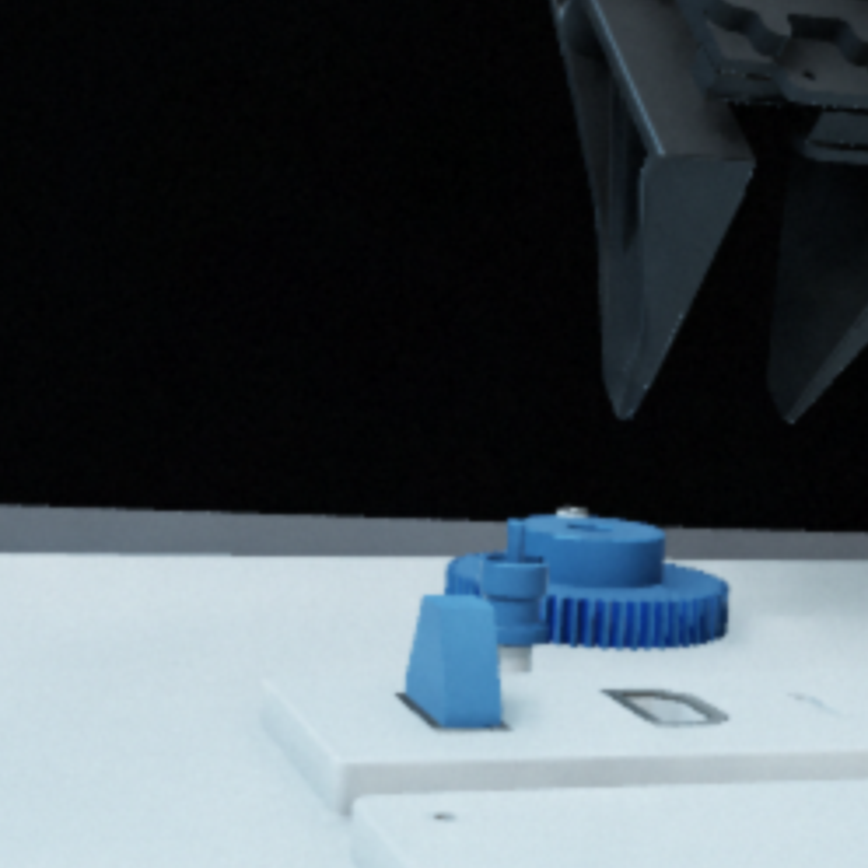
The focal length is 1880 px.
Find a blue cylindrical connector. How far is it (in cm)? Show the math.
Pixel: (523, 589)
Endpoints: (514, 522), (514, 647)
Size in the image = 647 - 522 = 125 px
True size ~ 2.2 cm
Distance from the camera = focal length * true size / size in the image = 1880 * 2.2 / 125 = 33.1 cm
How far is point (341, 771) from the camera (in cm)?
26.0
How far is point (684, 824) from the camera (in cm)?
24.0
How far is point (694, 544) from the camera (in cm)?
57.6
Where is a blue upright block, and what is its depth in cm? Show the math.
Pixel: (453, 635)
Endpoints: (455, 595), (455, 727)
Size in the image = 727 - 595 = 132 px
True size ~ 2.0 cm
Distance from the camera = focal length * true size / size in the image = 1880 * 2.0 / 132 = 28.5 cm
